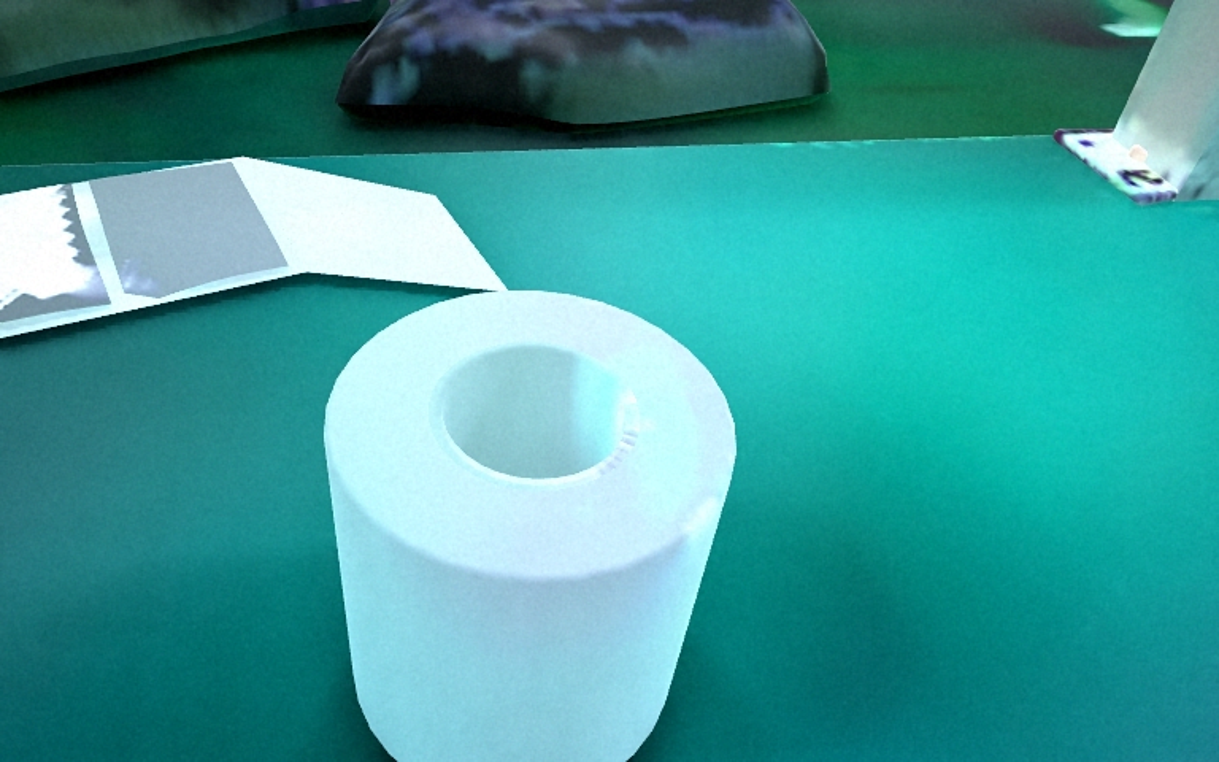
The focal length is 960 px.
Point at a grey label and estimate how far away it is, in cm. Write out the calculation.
Pixel: (162, 243)
Edges: (107, 243), (256, 206)
Apparent span = √((256 - 107)² + (243 - 206)²) = 154 px
Physical span ≈ 3.9 cm
Distance from the camera = focal length · physical span / apparent span = 960 · 3.9 / 154 = 24.3 cm
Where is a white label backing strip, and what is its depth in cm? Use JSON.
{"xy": [402, 230], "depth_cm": 26.7}
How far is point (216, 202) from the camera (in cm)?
26.5
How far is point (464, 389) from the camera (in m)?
0.143
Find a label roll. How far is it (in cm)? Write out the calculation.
Pixel: (476, 626)
Edges: (335, 526), (717, 526)
Apparent span = 717 - 335 = 382 px
Physical span ≈ 5.1 cm
Distance from the camera = focal length · physical span / apparent span = 960 · 5.1 / 382 = 12.8 cm
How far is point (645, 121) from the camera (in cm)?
35.9
